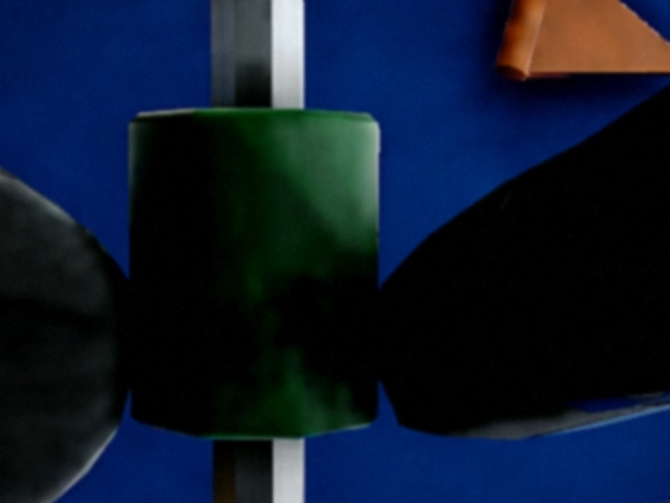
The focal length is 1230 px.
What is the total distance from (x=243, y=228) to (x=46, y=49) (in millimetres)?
106

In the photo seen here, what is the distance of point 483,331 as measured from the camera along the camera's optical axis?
0.258 ft

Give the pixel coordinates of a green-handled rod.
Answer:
(295, 207)

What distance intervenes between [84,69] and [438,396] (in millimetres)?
114

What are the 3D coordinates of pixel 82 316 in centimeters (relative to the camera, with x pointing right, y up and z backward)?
(-1.7, -0.4, -8.5)

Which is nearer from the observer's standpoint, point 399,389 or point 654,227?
point 654,227

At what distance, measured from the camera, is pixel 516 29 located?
0.19m

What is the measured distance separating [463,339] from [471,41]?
0.409 feet

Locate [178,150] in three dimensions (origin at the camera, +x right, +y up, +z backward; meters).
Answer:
(-0.011, 0.007, -0.089)

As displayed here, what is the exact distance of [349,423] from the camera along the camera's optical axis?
3.62 inches

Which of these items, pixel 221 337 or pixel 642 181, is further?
pixel 221 337

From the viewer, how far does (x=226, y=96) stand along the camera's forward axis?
0.09 meters

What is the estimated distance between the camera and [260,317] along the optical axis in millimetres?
88

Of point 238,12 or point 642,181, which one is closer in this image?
point 642,181

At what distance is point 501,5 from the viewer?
0.20 m

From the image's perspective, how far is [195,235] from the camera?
0.290ft

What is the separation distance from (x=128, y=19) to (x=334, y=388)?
0.362 ft

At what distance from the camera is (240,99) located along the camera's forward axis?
0.09 metres
